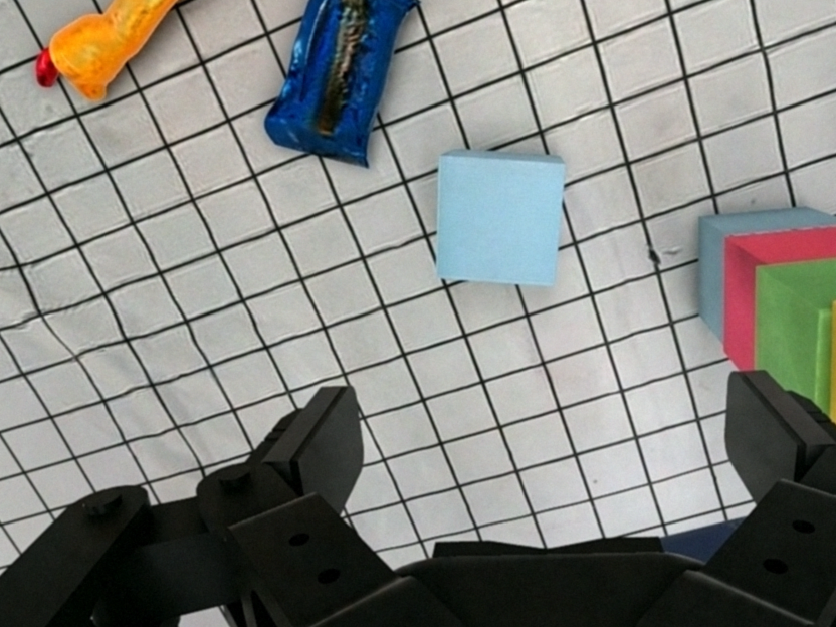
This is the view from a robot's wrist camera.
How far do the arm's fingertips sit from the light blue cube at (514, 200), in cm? 22.0 cm.
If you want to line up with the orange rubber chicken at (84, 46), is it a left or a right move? Should be left.
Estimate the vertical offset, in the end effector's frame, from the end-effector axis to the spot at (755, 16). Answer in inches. For the arm to point straight at the spot at (755, 16), its up/down shift in the gripper's frame is 5.0 in up.
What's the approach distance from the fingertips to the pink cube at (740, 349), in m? Something like 0.189 m.
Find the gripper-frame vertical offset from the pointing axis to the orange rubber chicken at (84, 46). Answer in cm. It's 10.9 cm up.
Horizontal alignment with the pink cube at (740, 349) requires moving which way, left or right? Pretty sure it's right.
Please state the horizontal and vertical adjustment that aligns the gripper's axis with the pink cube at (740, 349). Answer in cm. Move the gripper 11.4 cm right and 5.2 cm down.
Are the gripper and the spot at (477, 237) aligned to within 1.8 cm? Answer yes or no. no
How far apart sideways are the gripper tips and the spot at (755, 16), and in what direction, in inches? 5.2 in right, more or less.
